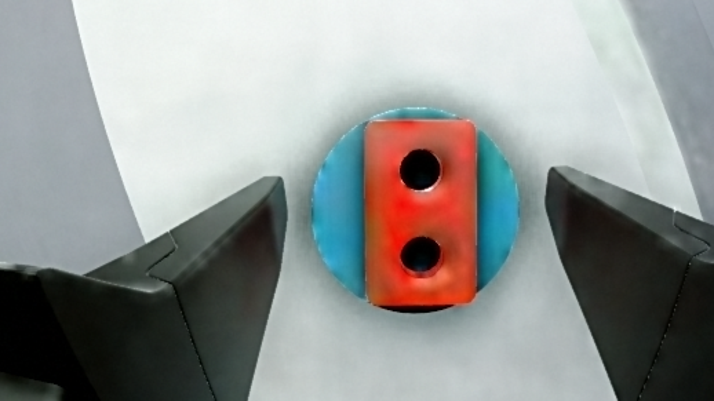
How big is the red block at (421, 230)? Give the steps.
Physical size ≈ 4.4 cm
Opposite edges: (421, 119), (421, 305)
Apparent size = 305 - 119 = 186 px
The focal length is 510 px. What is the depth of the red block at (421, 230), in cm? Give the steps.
Depth = focal length * physical size / apparent size = 510 * 4.4 / 186 = 12.1 cm
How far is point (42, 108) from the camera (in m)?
0.14
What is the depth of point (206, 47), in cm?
13.7
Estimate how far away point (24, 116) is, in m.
0.13
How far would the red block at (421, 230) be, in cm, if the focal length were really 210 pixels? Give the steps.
Depth = focal length * physical size / apparent size = 210 * 4.4 / 186 = 5.0 cm
